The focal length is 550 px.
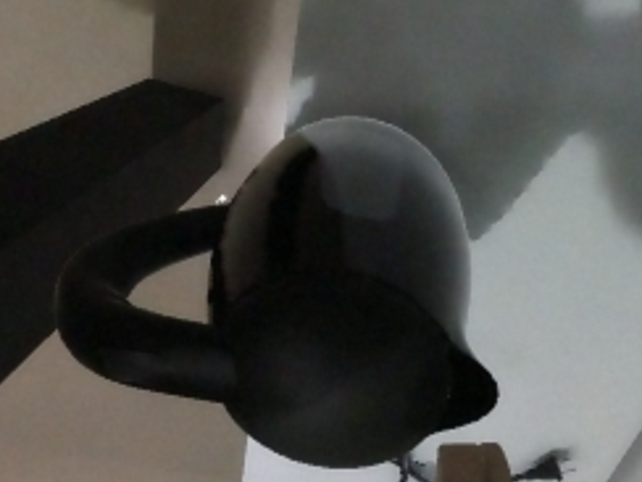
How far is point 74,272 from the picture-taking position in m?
0.297

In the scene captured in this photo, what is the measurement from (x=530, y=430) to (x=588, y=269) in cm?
19.1

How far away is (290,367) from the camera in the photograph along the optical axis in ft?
0.792

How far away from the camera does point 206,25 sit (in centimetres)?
118.6

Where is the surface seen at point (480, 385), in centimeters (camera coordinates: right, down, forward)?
(7.9, 7.2, 25.5)

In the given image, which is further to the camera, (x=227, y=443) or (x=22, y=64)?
(x=227, y=443)

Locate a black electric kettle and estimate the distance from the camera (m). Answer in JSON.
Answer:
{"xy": [359, 275], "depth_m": 0.236}

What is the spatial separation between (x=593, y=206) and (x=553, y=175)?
43 mm

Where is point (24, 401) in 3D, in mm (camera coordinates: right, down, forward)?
(-774, 464, 1695)

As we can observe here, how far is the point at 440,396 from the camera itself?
24.2 centimetres

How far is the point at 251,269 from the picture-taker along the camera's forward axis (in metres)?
0.257

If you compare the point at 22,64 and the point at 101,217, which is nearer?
the point at 101,217

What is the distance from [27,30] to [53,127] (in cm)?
43.0

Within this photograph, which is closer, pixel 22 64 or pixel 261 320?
pixel 261 320

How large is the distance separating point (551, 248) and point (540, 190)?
2.03 inches

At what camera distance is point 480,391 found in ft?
0.838

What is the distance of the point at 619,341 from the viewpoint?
0.455 meters

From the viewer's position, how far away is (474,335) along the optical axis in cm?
48.2
